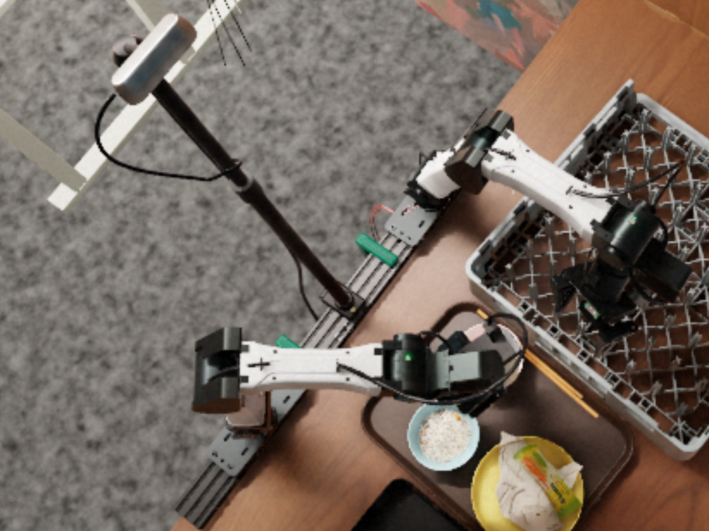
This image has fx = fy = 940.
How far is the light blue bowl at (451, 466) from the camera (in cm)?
158.5
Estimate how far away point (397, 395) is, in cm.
124.0
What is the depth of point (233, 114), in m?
2.673
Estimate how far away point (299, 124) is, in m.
2.651
